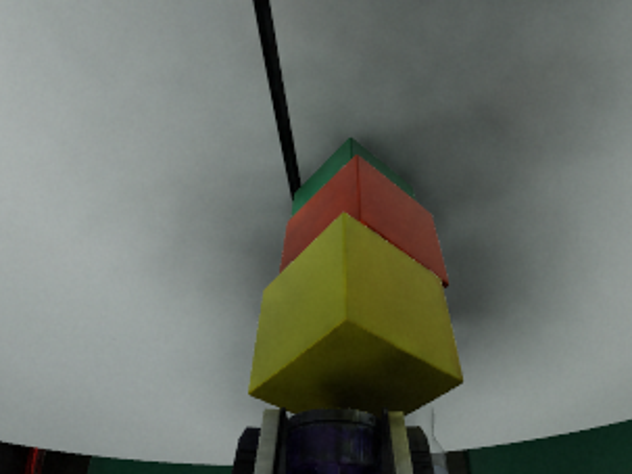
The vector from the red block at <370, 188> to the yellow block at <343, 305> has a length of 7.2 centimetres.
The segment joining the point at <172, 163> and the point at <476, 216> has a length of 18.8 centimetres.
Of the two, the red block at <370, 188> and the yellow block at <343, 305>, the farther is the red block.
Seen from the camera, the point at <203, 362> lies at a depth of 38.1 centimetres.
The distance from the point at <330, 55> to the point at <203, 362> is 27.6 centimetres.
